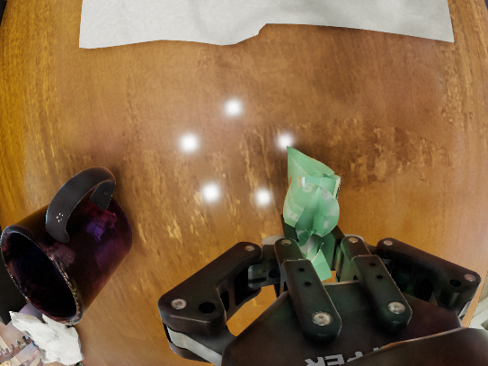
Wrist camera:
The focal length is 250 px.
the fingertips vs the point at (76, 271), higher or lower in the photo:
higher
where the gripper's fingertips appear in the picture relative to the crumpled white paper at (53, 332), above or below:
above
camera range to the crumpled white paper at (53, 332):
0.199 meters
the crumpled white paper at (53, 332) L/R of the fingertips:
left
